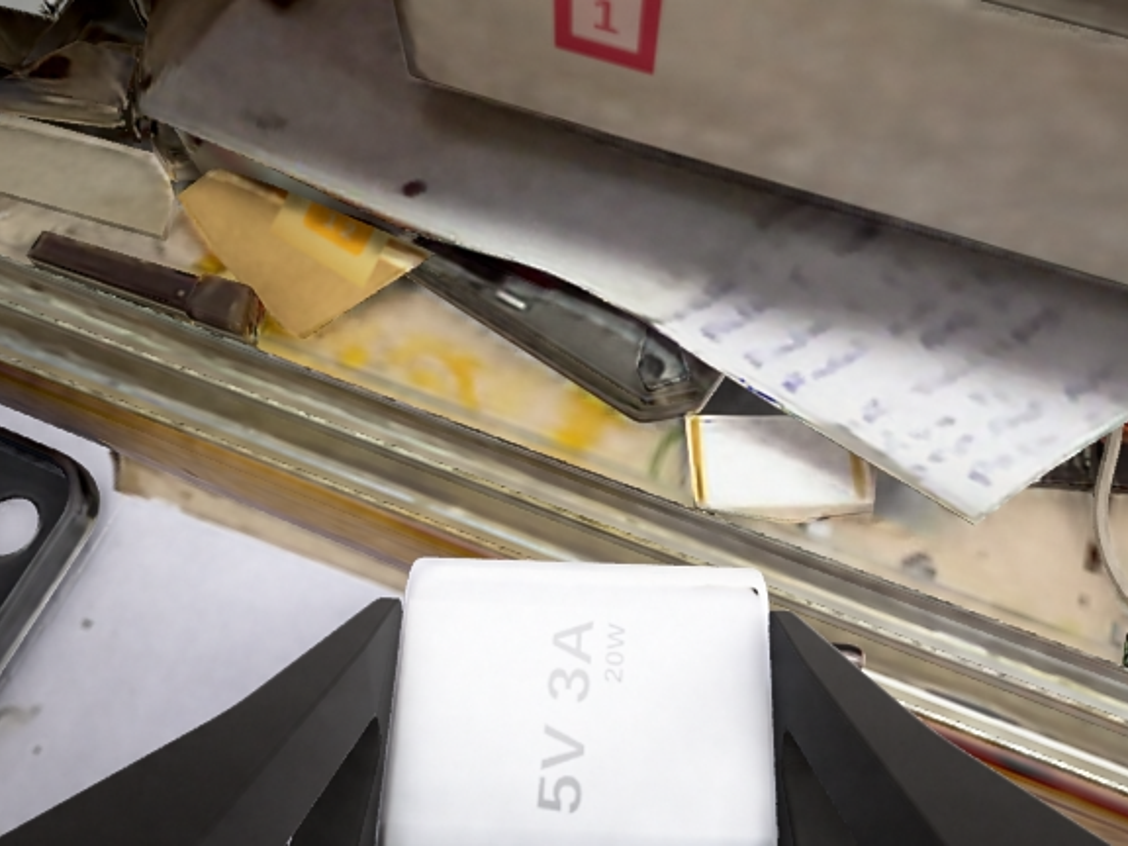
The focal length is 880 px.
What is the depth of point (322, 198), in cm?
18.8
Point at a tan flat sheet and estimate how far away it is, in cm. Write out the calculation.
Location: (263, 224)
Endpoints: (268, 315), (315, 203)
Apparent size = sqrt((315 - 268)^2 + (315 - 203)^2) = 121 px
Real size: about 2.6 cm
Distance from the camera = focal length * real size / apparent size = 880 * 2.6 / 121 = 18.9 cm
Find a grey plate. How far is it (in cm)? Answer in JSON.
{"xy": [59, 161], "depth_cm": 20.4}
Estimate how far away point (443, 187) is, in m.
0.16
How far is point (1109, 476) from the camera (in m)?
0.17
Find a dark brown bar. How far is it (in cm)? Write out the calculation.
Location: (224, 312)
Endpoints: (37, 238), (264, 320)
Apparent size = sqrt((264 - 37)^2 + (320 - 238)^2) = 241 px
Real size: about 5.4 cm
Distance from the camera = focal length * real size / apparent size = 880 * 5.4 / 241 = 19.7 cm
